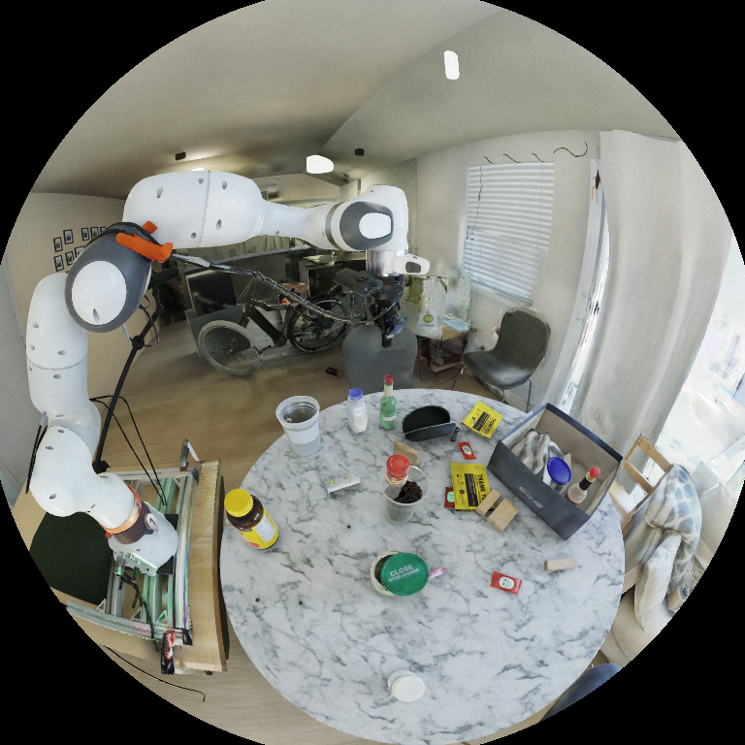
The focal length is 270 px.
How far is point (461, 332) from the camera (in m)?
2.104
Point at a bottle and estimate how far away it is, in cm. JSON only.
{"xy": [257, 533], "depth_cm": 42.0}
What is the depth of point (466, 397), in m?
0.930
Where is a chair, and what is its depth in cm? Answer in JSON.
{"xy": [516, 337], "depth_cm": 173.0}
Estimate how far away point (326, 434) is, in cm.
78.5
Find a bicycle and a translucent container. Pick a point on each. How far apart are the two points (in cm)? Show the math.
Bicycle: pixel (290, 315), depth: about 235.1 cm
Translucent container: pixel (306, 444), depth: about 68.1 cm
Gap across the image: about 92.2 cm
Depth gap = 235.1 - 68.1 = 167.0 cm
Distance = sqrt(gap across the image^2 + depth gap^2) = sqrt(92.2^2 + 167.0^2) = 190.8 cm
